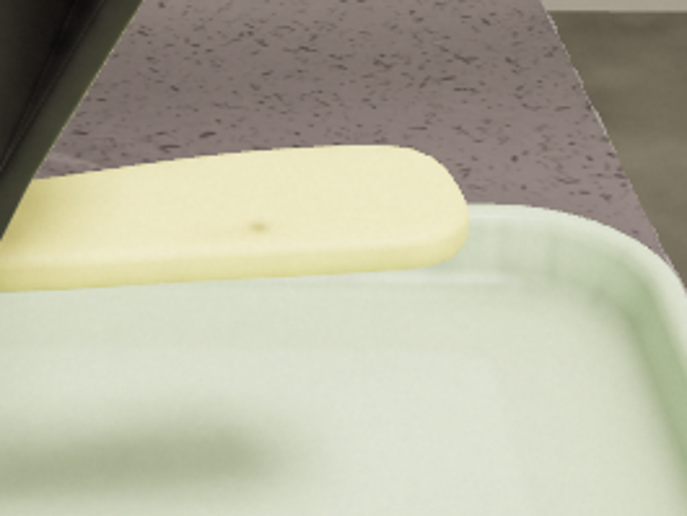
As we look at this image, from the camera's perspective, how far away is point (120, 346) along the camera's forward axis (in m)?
0.341

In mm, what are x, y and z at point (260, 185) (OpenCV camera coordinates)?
(-10, -9, 261)

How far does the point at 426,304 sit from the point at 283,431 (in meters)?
0.047

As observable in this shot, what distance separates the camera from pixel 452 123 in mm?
427

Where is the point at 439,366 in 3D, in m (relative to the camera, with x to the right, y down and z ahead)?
(0.015, 0.018, 0.341)

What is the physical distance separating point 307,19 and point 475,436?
0.170 metres

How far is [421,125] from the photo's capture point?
1.396ft

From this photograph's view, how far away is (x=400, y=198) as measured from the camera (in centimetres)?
26.2

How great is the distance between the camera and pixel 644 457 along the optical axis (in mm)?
322

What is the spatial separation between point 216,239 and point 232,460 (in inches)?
2.79

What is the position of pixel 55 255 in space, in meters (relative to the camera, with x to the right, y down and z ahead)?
(-0.034, 0.000, 0.248)

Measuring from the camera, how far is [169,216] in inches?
10.02

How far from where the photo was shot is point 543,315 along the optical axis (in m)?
0.357

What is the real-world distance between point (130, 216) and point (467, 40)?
0.727 feet

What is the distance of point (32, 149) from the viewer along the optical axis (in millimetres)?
230

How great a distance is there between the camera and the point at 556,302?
361 millimetres

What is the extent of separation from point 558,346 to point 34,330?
8.6cm
